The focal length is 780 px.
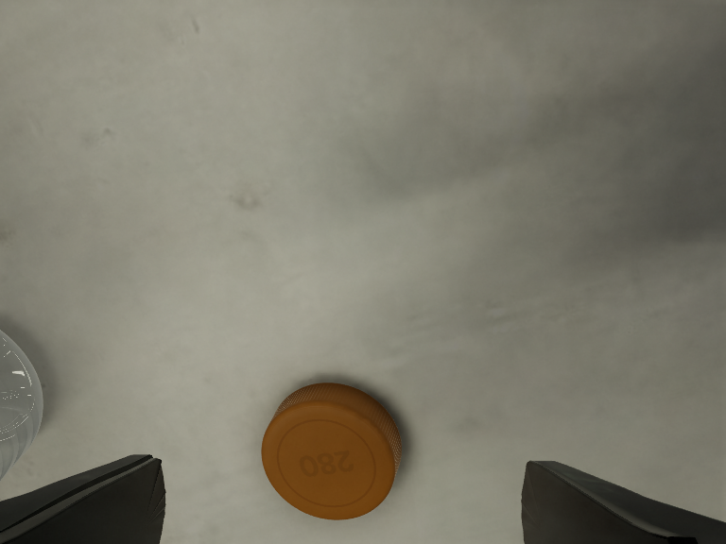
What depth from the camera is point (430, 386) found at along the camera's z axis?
217 mm

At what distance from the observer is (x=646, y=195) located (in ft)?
0.616

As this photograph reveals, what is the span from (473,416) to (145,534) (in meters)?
0.113

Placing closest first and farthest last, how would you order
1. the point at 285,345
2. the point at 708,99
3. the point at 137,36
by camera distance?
the point at 708,99, the point at 137,36, the point at 285,345

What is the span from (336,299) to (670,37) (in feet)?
0.346

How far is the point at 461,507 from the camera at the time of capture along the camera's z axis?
0.228 meters

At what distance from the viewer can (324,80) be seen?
19.4 cm

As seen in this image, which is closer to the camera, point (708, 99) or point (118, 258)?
point (708, 99)

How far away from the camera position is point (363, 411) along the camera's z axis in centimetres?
21.4

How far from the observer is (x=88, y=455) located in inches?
9.86

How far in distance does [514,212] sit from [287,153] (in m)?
0.060

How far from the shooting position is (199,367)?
230 mm

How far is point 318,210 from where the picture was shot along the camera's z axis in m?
0.206

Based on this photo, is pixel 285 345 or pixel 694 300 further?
pixel 285 345

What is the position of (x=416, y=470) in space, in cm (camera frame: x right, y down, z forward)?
(1.6, 5.8, 22.7)

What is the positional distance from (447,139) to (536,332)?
2.22 inches

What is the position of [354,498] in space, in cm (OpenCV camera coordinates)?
(-0.2, 6.5, 22.1)
